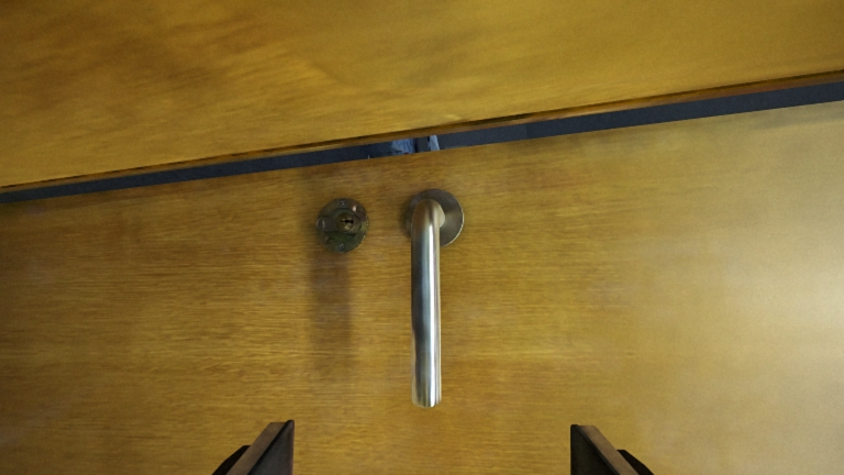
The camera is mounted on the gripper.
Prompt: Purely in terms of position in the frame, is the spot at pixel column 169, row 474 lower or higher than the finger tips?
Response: Lower

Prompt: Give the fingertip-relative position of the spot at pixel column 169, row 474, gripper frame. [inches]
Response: 9.2in left, 6.0in down, 5.5in forward

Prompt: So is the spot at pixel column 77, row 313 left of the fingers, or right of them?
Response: Left

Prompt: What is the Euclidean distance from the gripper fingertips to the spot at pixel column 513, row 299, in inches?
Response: About 5.0in

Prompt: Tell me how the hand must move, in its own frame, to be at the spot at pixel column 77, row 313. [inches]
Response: 14.3in left, 0.6in down, 6.9in forward

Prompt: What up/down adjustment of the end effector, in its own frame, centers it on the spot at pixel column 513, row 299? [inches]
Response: 0.7in up

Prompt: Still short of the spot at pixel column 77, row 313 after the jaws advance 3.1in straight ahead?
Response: Yes

